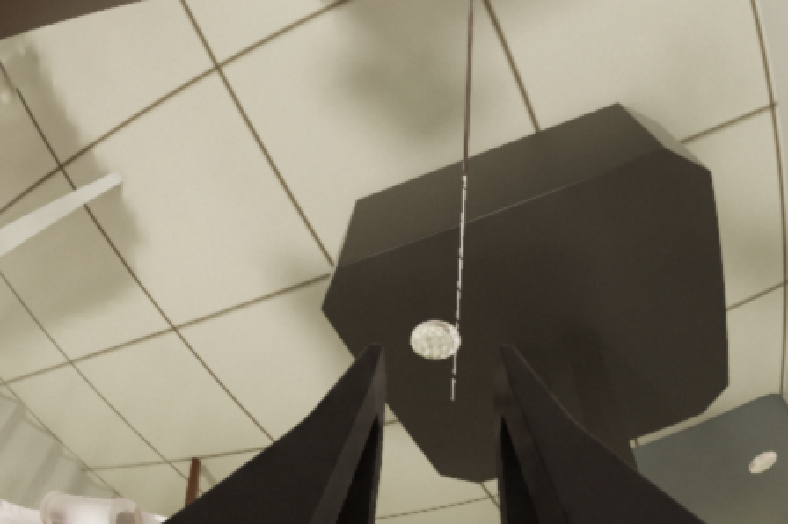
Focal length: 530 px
(1) Along the gripper's forward direction, how far do the fingertips have left to the white button at (437, 342) (cm)?
Solution: 0.9 cm
(2) Is the spot at (150, 514) less than 30 cm away from the gripper tips or not?
Solution: yes
